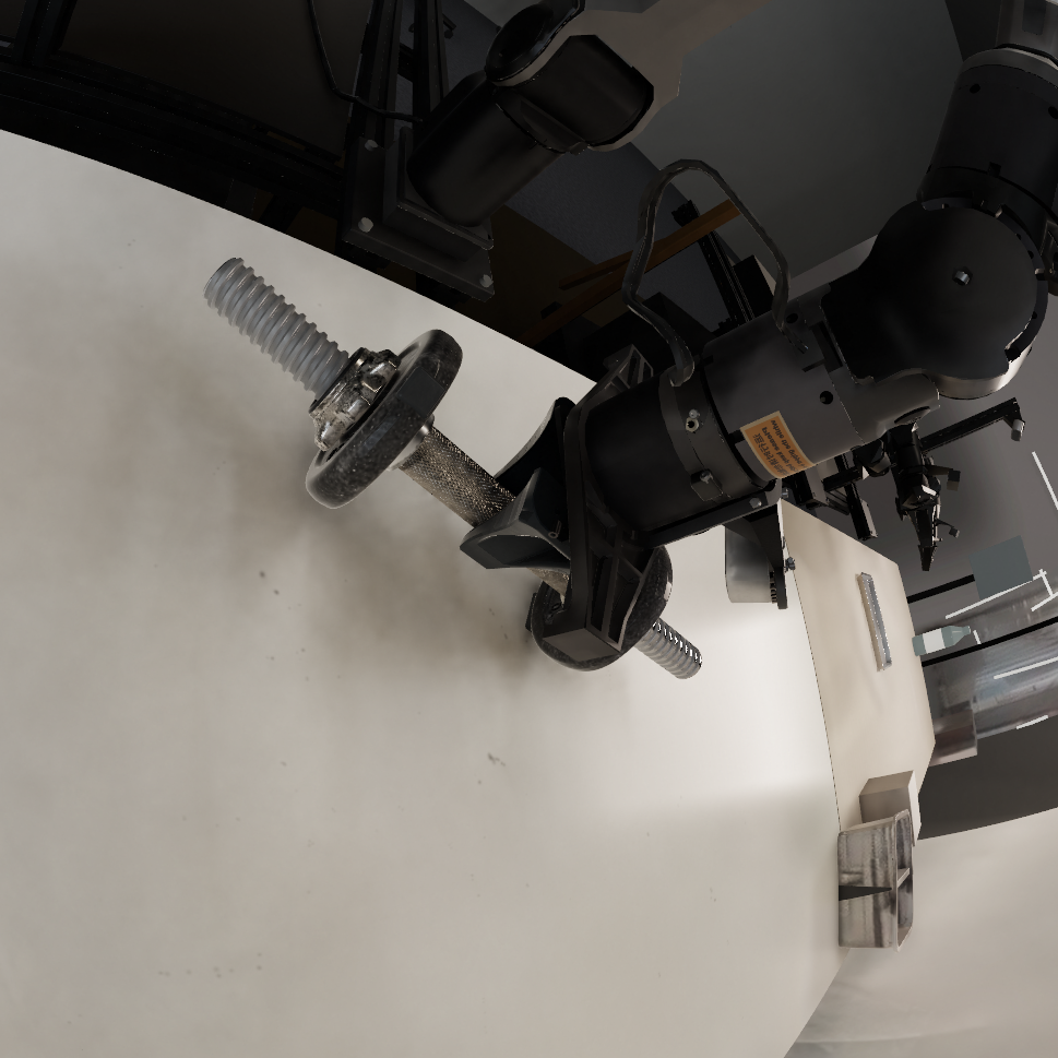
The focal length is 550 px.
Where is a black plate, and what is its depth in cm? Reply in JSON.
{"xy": [400, 393], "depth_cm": 19.4}
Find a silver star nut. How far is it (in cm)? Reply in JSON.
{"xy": [367, 367], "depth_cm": 21.4}
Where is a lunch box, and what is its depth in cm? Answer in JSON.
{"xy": [865, 899], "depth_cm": 51.4}
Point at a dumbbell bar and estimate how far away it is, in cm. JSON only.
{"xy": [245, 290], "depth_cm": 18.9}
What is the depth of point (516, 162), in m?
0.293
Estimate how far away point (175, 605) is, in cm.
18.0
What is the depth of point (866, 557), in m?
1.307
